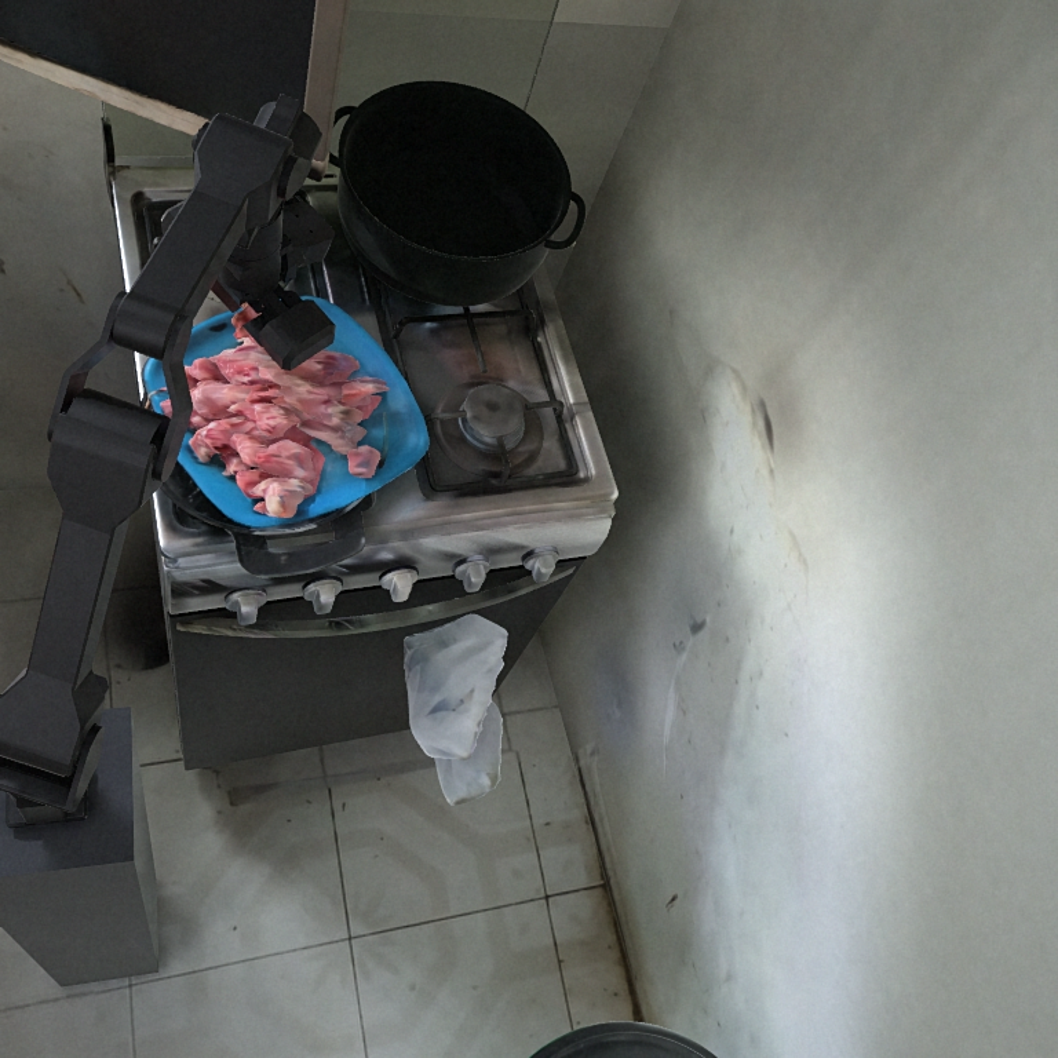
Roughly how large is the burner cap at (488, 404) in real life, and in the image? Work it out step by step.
True size ~ 6.7 cm
Endpoints: (473, 389), (515, 431)
Size in pixels = sqrt((515 - 473)**2 + (431 - 389)**2) = 59 px
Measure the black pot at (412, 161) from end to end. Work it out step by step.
True size ~ 27.4 cm
Endpoints: (408, 82), (497, 298)
Size in pixels = sqrt((497 - 408)**2 + (298 - 82)**2) = 234 px
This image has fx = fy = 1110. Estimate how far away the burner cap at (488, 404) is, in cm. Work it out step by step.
Depth = focal length * true size / size in pixels = 1110 * 6.7 / 59 = 126.1 cm
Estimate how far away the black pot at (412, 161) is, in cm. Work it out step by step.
Depth = focal length * true size / size in pixels = 1110 * 27.4 / 234 = 130.0 cm
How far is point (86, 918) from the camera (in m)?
1.184
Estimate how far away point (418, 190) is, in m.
1.345
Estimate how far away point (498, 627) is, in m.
1.332
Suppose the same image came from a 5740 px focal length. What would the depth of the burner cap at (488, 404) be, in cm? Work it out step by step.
Depth = focal length * true size / size in pixels = 5740 * 6.7 / 59 = 651.8 cm
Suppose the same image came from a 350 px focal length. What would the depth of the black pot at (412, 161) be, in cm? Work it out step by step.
Depth = focal length * true size / size in pixels = 350 * 27.4 / 234 = 41.0 cm
